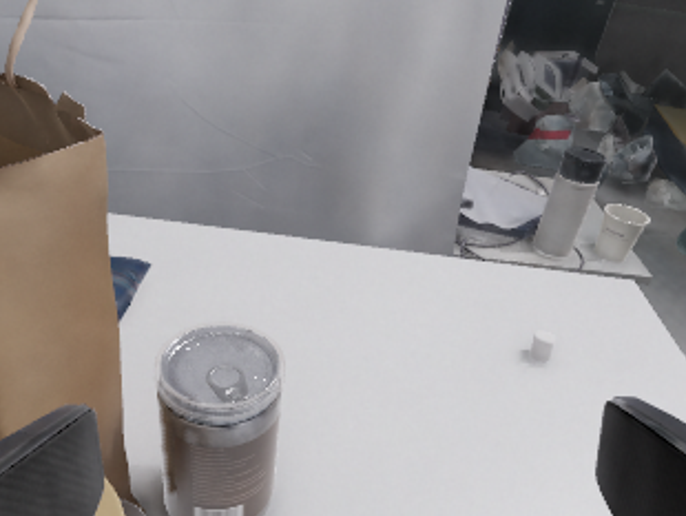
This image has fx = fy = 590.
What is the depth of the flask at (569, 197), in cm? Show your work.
True size ≈ 18.7 cm
Edge pixels: (549, 254), (588, 148)
Size in pixels = √((588 - 549)² + (254 - 148)²) = 113 px
Depth = focal length · true size / size in pixels = 590 · 18.7 / 113 = 97.6 cm
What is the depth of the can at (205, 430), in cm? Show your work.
True size ≈ 6.7 cm
Edge pixels: (159, 430), (278, 430)
Size in pixels = 278 - 159 = 119 px
Depth = focal length · true size / size in pixels = 590 · 6.7 / 119 = 33.2 cm
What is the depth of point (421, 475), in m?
0.432
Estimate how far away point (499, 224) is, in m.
1.039
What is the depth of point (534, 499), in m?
0.426
